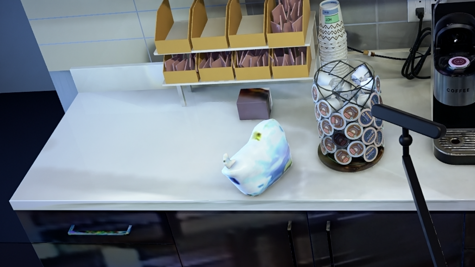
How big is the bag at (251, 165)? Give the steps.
Actual size ≈ 21.0 cm
Edge pixels: (232, 183), (285, 136)
Size in pixels = sqrt((285 - 232)^2 + (183 - 136)^2) = 71 px
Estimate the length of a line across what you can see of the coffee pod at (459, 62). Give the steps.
Actual size ≈ 5.0 cm
Edge pixels: (448, 62), (468, 62)
Size in pixels = 468 - 448 = 20 px
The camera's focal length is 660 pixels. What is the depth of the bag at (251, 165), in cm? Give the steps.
Depth = focal length * actual size / size in pixels = 660 * 21.0 / 71 = 195.2 cm
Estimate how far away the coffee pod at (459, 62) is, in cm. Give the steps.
Depth = focal length * actual size / size in pixels = 660 * 5.0 / 20 = 165.0 cm
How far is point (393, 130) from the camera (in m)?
2.014
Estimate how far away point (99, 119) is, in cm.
234.3
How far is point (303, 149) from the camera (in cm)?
201.5
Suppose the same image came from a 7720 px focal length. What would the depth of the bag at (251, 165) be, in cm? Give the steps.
Depth = focal length * actual size / size in pixels = 7720 * 21.0 / 71 = 2283.4 cm
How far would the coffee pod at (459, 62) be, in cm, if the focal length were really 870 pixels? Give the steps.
Depth = focal length * actual size / size in pixels = 870 * 5.0 / 20 = 217.5 cm
